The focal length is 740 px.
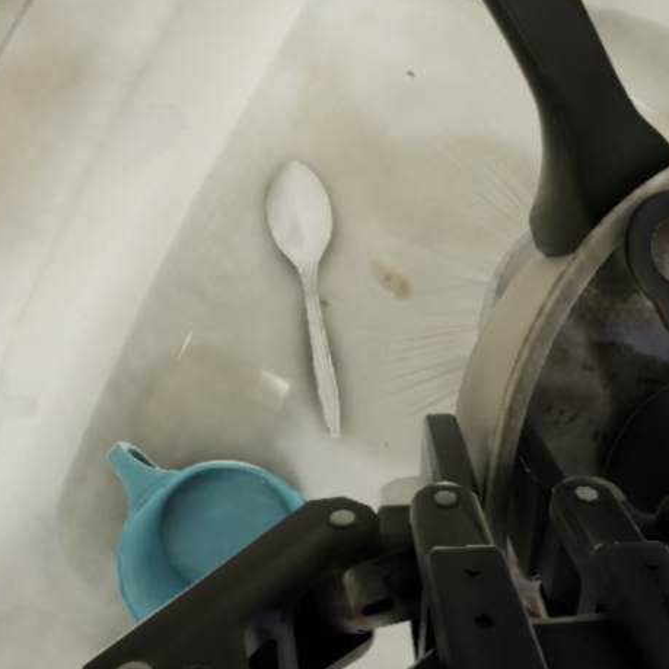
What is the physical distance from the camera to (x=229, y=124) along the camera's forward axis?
337mm

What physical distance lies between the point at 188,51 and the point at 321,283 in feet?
0.599

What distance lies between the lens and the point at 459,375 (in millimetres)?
395

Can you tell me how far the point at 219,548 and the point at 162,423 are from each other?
73 mm

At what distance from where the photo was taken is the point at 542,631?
93 millimetres

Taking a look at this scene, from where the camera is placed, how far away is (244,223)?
37.4cm

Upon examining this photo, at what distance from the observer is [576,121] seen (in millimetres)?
148

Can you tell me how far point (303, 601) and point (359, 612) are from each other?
12 millimetres

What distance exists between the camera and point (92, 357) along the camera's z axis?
0.291 m

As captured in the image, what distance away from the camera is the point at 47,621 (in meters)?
0.291

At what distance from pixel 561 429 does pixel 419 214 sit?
0.209 metres

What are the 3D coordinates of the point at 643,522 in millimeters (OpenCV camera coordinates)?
(57, 33, 123)

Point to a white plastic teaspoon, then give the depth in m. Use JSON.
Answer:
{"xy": [293, 204], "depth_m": 0.367}

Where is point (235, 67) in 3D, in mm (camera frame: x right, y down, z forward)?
(-40, -109, 286)

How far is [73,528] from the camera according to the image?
13.97 inches
